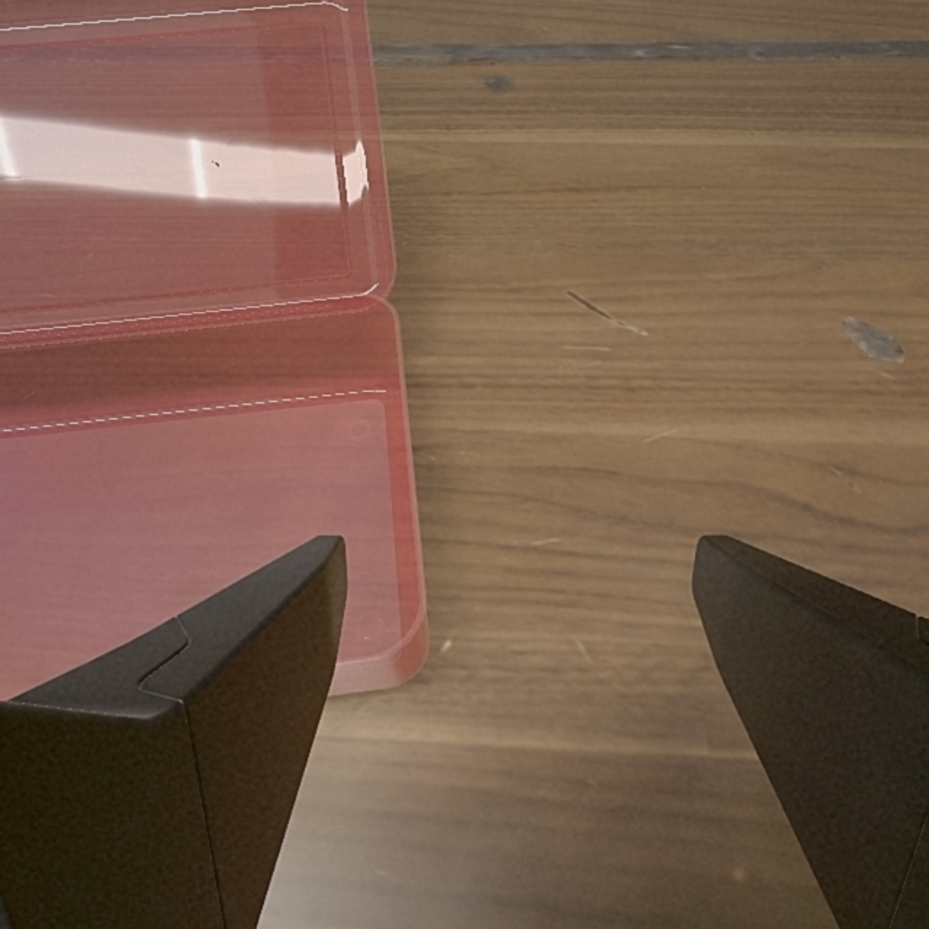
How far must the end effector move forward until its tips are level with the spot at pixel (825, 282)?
roughly 0.19 meters
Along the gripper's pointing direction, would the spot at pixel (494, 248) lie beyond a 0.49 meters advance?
no
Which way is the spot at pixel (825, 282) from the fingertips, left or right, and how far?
right 0.14 meters
